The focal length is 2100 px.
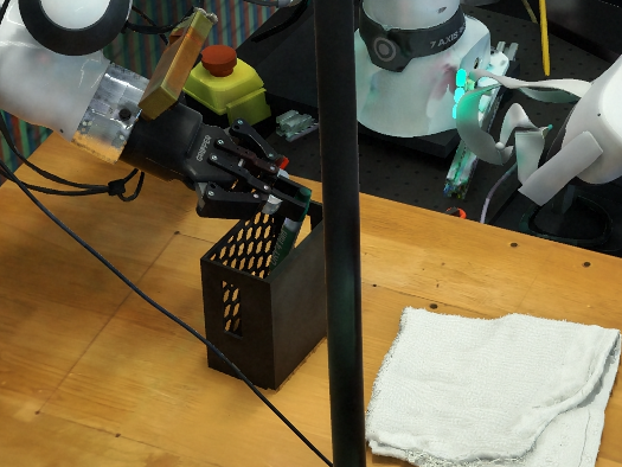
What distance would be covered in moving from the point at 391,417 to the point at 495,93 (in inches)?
26.31

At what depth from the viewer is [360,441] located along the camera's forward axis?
5.532 feet

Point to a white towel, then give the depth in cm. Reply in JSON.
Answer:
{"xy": [551, 371], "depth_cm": 203.2}

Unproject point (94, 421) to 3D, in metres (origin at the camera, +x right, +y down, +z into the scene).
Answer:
(-0.207, 0.180, 2.011)

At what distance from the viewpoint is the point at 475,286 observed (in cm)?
215.9

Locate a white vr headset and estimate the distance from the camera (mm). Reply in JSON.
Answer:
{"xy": [621, 126], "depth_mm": 2223}

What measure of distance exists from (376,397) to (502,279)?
9.73 inches

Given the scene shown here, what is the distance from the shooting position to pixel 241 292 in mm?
1984

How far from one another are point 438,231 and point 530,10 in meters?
0.63

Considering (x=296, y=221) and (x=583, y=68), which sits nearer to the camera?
(x=296, y=221)

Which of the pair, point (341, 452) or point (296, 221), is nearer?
point (341, 452)

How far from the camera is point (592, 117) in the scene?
7.318 ft

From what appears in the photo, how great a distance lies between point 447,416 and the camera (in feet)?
6.52

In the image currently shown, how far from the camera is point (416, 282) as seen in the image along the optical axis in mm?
2167

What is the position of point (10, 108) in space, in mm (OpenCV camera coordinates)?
(-285, -118, 1986)

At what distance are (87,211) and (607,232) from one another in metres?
0.58

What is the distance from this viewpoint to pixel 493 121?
8.384ft

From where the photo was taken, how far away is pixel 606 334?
2056mm

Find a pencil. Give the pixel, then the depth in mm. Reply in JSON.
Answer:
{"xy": [544, 26], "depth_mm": 2690}

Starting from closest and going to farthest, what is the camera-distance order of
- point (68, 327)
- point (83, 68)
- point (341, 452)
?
1. point (341, 452)
2. point (83, 68)
3. point (68, 327)
